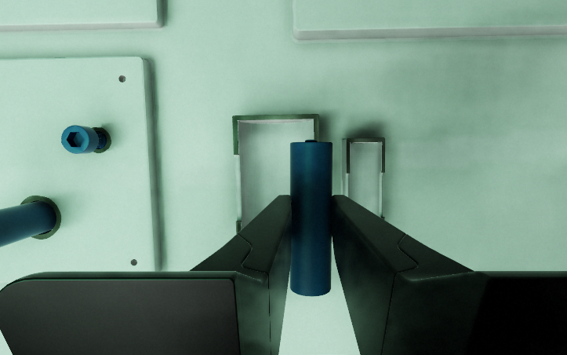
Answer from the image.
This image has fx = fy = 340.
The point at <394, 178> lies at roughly 0.174 metres from the camera.
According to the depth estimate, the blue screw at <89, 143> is 0.146 metres from the camera.
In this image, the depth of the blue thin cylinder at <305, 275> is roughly 0.107 metres.
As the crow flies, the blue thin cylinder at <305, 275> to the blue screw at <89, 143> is 0.110 metres.
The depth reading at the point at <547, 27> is 0.157 metres.
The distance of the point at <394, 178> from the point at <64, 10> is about 0.179 metres.
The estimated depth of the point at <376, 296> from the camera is 0.070 metres.
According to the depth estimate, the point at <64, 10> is 0.159 metres from the camera.
